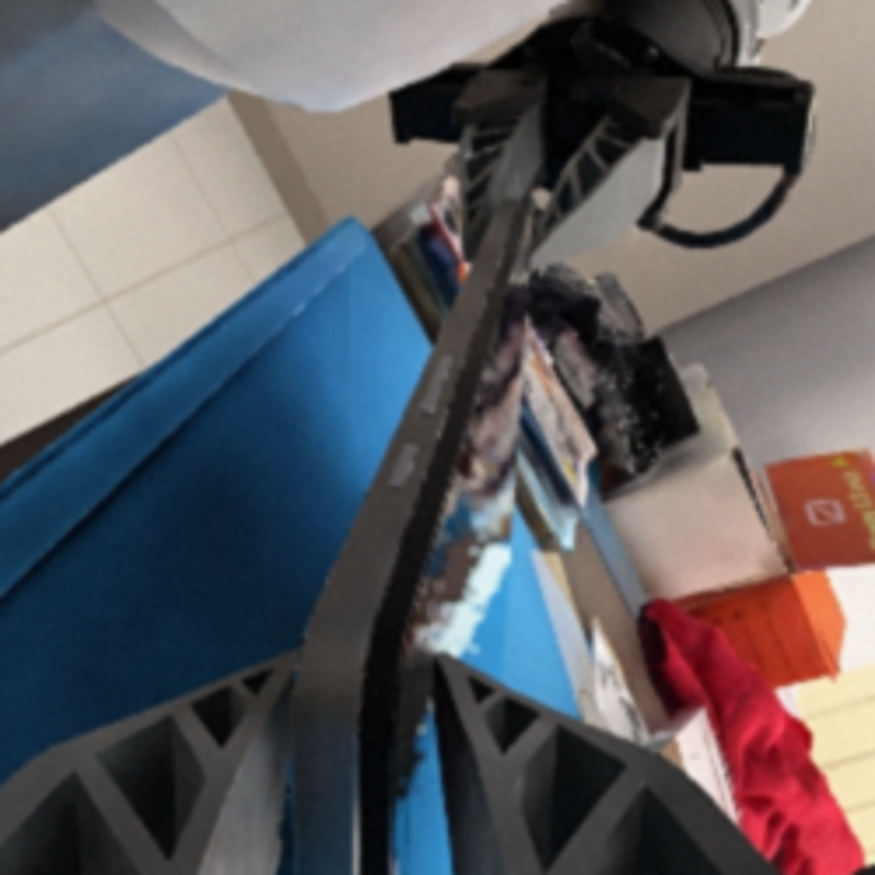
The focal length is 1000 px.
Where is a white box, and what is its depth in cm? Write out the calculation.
Position in the image: (708, 540)
Endpoints: (609, 518), (737, 469)
Span in pixels = sqrt((737 - 609)**2 + (518 - 469)**2) = 137 px
True span ~ 9.5 cm
Distance = focal length * true span / span in pixels = 1000 * 9.5 / 137 = 69.3 cm
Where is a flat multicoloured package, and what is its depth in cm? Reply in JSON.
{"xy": [544, 407], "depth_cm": 51.9}
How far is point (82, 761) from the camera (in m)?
0.077
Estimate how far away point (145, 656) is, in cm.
20.2
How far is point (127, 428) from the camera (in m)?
0.228
